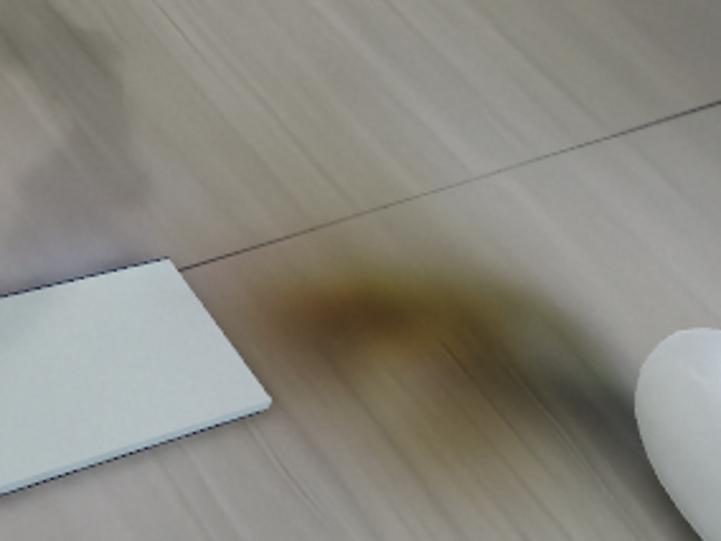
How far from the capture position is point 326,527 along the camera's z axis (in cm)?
94.8

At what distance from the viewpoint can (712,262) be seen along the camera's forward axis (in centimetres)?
127.3

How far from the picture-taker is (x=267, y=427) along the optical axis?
0.993m

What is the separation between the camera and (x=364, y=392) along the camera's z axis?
104.2 centimetres

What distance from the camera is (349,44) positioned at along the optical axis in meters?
1.351

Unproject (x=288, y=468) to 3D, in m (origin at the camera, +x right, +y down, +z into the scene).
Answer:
(-0.050, 0.137, 0.973)

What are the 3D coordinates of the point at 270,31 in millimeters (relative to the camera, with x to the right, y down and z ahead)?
(-86, -228, 1328)

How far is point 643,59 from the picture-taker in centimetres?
149.1

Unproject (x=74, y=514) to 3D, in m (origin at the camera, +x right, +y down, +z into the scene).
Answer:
(-0.181, 0.155, 0.902)

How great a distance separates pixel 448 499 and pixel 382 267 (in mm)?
227

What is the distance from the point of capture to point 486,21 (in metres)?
1.452

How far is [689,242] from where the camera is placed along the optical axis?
1285 mm

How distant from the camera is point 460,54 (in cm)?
139.5
